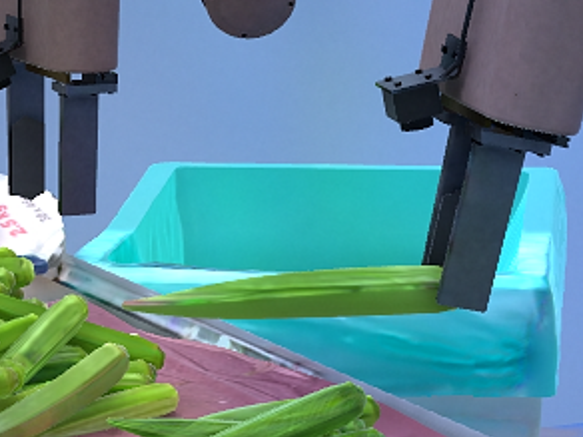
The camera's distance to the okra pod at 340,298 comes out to two hundred three centimetres.
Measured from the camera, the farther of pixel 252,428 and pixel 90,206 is pixel 90,206.
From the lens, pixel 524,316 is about three hundred seven centimetres away.
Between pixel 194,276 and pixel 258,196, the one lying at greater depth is pixel 258,196.
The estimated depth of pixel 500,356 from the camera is three hundred six centimetres.
